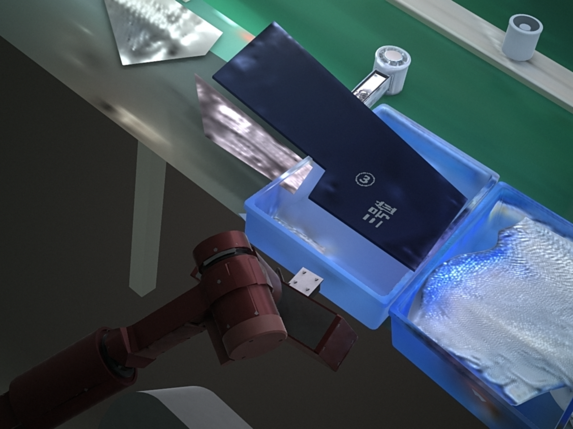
<question>Which is the far one, the dark blue rectangular sheet at x=387, y=206 or the plastic cup at x=523, y=41?</question>
<answer>plastic cup</answer>
<question>Estimate, in the real 3D scene, the distance from the dark blue rectangular sheet at x=387, y=206 to the plastic cup at x=523, y=41. [m] Leave out the unit.</question>
<answer>0.51</answer>
<question>Which sits in front relative to the camera, the surface at x=330, y=295 or the surface at x=311, y=346?</question>
<answer>surface at x=311, y=346</answer>
<question>Could you estimate how far the surface at x=301, y=220 is from the camera? [m] Leave out the unit.</question>
<answer>1.57</answer>
<question>How far away does the surface at x=349, y=246 sit from the point where this was shot? [m] Leave out the unit.</question>
<answer>1.55</answer>
<question>What's the z-distance of the surface at x=472, y=218 from the camera? [m] Leave out the unit.</question>
<answer>1.53</answer>
<question>What distance separates the surface at x=335, y=301 from the camera? [m] Leave out the unit.</question>
<answer>1.47</answer>
<question>does the surface at x=346, y=101 exceed 4 m in distance from the camera
Write 1 for yes and 0 for no.</question>
<answer>0</answer>
